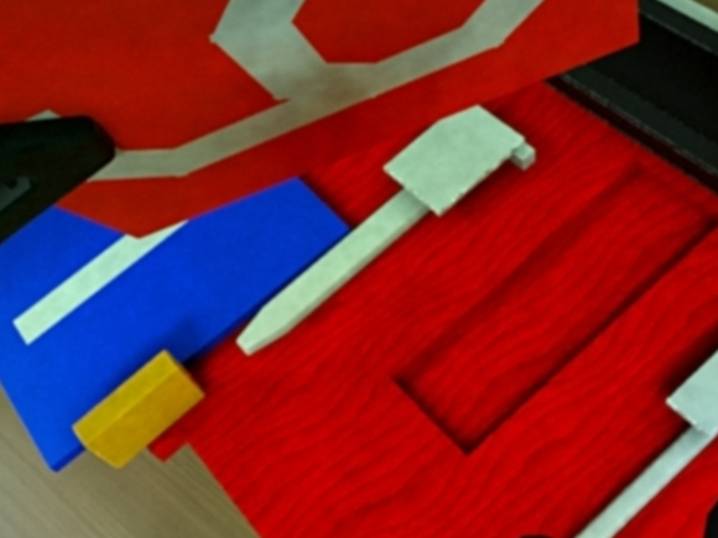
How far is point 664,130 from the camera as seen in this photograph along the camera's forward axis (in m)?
0.28

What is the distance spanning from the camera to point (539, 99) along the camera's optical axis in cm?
31.0

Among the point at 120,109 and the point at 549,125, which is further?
the point at 549,125

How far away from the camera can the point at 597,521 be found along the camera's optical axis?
233mm

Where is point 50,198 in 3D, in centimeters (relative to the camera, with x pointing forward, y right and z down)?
(16.7, -6.0, -1.4)

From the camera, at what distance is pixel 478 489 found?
0.813 feet

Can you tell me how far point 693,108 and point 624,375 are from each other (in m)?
0.10

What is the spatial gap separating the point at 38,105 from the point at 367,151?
0.18 metres

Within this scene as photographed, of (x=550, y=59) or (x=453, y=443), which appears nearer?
(x=550, y=59)

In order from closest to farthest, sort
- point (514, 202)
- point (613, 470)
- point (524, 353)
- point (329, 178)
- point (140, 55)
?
1. point (140, 55)
2. point (613, 470)
3. point (524, 353)
4. point (514, 202)
5. point (329, 178)

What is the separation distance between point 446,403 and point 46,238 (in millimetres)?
161

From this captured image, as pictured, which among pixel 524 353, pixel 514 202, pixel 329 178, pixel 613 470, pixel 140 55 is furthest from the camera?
pixel 329 178

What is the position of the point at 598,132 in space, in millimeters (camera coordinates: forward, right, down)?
(298, 80, -46)

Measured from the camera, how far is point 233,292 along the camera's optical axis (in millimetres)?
292

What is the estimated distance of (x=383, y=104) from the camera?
18.2 centimetres

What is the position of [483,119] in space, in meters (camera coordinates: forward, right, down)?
(0.300, 0.042, -0.051)

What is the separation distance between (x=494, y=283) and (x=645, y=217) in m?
0.05

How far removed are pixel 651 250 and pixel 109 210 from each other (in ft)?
0.56

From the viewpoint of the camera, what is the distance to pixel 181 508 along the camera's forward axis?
1.268ft

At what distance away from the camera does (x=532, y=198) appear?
291 mm

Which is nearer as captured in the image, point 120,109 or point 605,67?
point 120,109

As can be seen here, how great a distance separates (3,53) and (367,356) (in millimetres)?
166

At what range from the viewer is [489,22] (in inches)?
6.38
